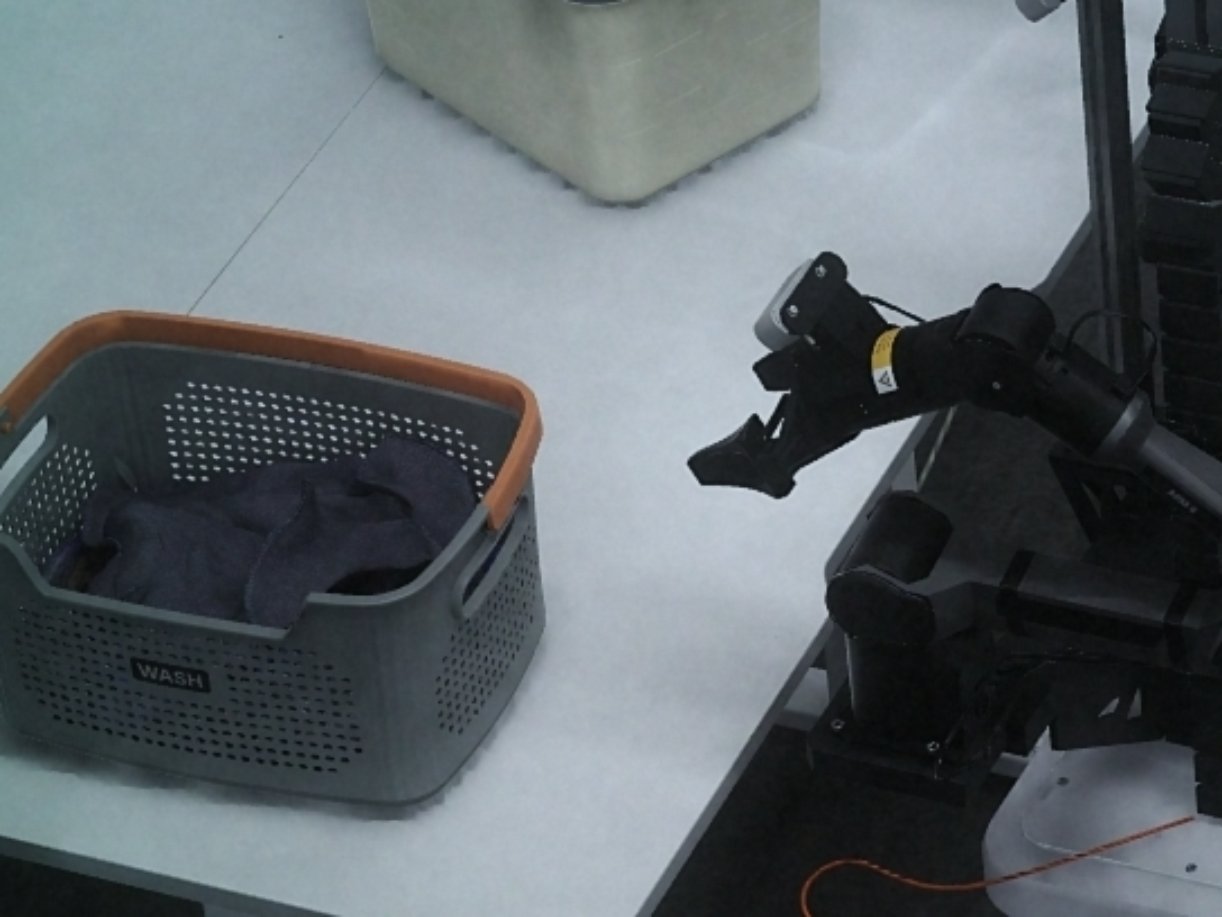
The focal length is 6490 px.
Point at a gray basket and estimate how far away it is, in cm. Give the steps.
Location: (90, 378)
Edges: (204, 781), (280, 328)
Apparent size = sqrt((280 - 204)^2 + (781 - 328)^2) = 459 px
Real size: about 32.8 cm
Distance from the camera = focal length * real size / apparent size = 6490 * 32.8 / 459 = 463.8 cm
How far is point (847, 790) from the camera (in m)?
5.512
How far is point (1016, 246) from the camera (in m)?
4.847
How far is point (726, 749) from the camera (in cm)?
441.1
